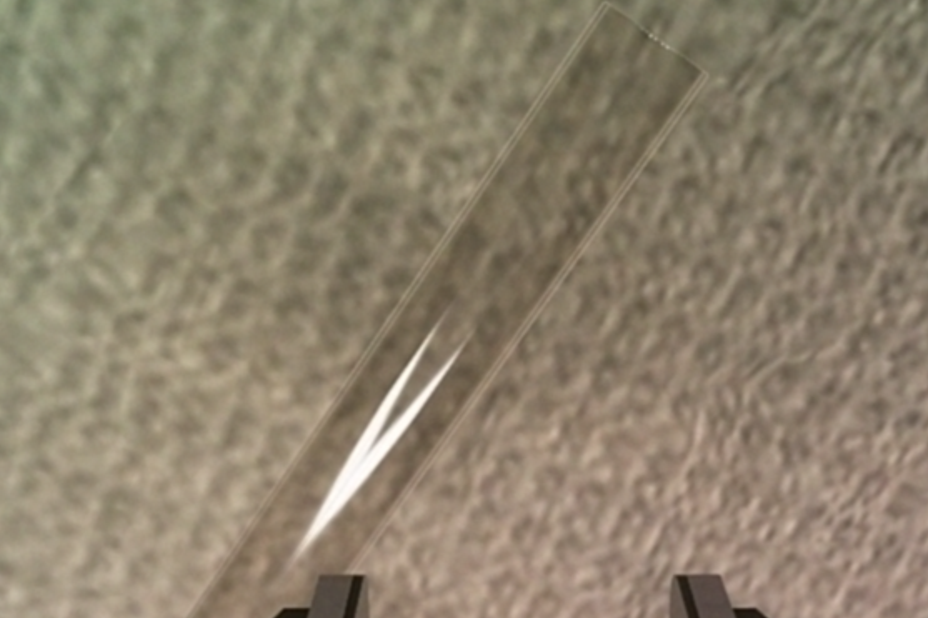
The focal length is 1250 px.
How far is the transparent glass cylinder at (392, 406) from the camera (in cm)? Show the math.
True size ≈ 1.9 cm
Edge pixels: (349, 376), (444, 442)
Size in pixels = sqrt((444 - 349)^2 + (442 - 376)^2) = 116 px
Distance = focal length * true size / size in pixels = 1250 * 1.9 / 116 = 20.5 cm
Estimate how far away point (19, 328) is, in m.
0.216
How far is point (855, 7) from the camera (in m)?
0.202
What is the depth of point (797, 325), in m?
0.219
